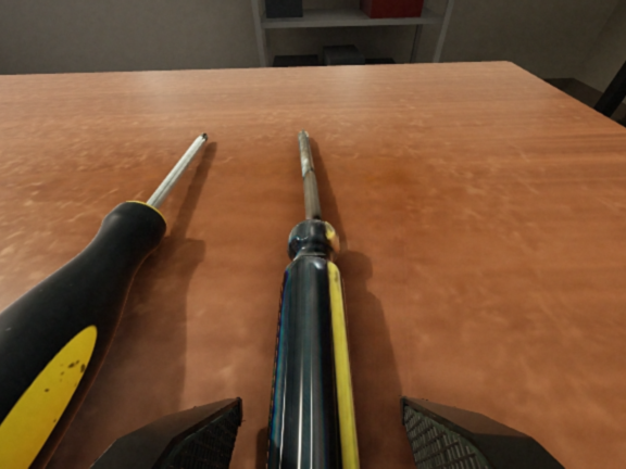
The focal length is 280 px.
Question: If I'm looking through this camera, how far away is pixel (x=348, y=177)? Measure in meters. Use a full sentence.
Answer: Pixel (x=348, y=177) sits 0.132 meters from the camera.

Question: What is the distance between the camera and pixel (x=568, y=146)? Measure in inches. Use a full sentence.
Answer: The camera is separated from pixel (x=568, y=146) by 5.8 inches.

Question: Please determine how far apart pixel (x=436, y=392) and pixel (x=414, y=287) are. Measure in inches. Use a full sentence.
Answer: The estimated distance from pixel (x=414, y=287) to pixel (x=436, y=392) is 1.2 inches.

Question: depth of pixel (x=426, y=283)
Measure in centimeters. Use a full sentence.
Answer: In this image, the depth of pixel (x=426, y=283) is roughly 9.0 centimeters.

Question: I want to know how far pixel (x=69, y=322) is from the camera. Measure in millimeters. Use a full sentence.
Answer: Pixel (x=69, y=322) has a depth from the camera of 62 millimeters.

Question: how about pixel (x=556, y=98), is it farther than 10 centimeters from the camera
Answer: yes

